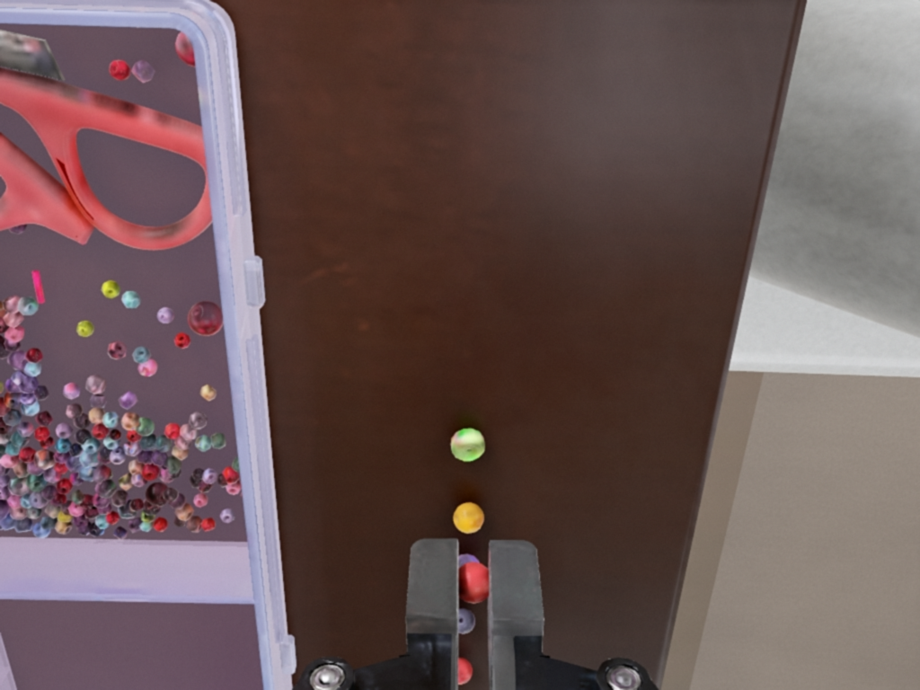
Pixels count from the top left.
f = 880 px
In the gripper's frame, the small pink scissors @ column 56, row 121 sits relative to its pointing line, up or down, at 7 cm up.
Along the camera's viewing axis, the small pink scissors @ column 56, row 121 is 14 cm out.
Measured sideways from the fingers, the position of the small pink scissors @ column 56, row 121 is 7 cm left.
